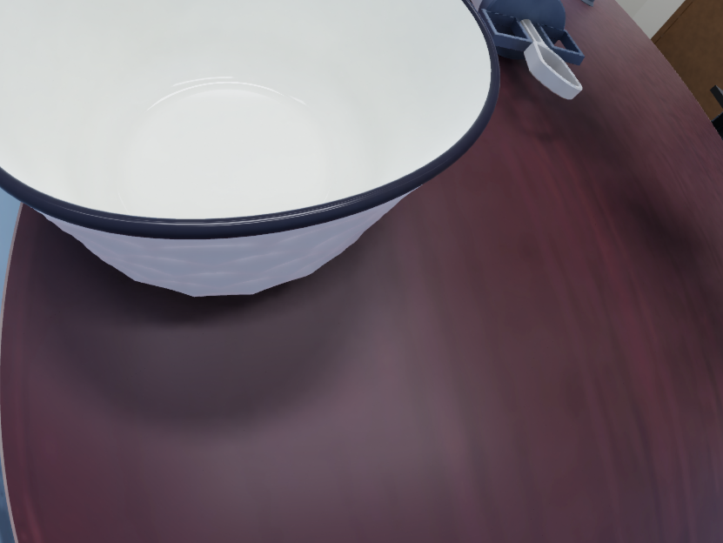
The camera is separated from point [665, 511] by 4.3 in.
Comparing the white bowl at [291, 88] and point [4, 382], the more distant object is the white bowl at [291, 88].
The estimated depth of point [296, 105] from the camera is 5.1 in.
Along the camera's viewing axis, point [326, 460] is 3.7 in out.
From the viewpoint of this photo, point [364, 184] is 4.5 in away.
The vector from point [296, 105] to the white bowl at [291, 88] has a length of 0.3 in.
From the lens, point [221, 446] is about 3.5 in away.
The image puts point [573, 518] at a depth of 4.0 in.
